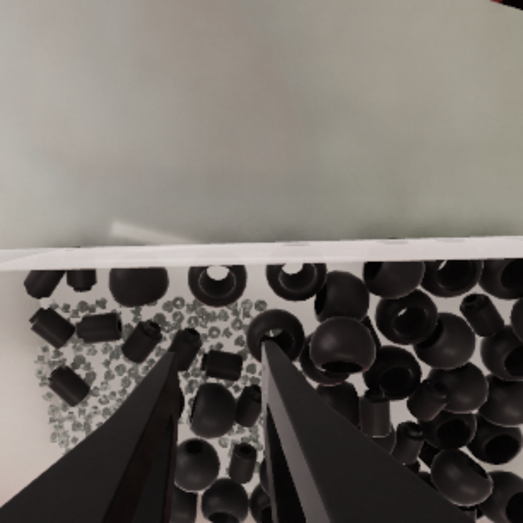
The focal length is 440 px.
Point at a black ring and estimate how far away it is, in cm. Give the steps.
Position in the image: (207, 289)
Edge pixels: (188, 286), (246, 286)
Span in pixels = 246 - 188 = 58 px
Physical span ~ 1.7 cm
Distance from the camera = focal length * physical span / span in pixels = 440 * 1.7 / 58 = 12.9 cm
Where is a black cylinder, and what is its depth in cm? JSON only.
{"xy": [188, 342], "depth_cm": 13.3}
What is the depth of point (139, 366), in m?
0.146
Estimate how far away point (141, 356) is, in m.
0.135
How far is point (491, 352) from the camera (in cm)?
13.4
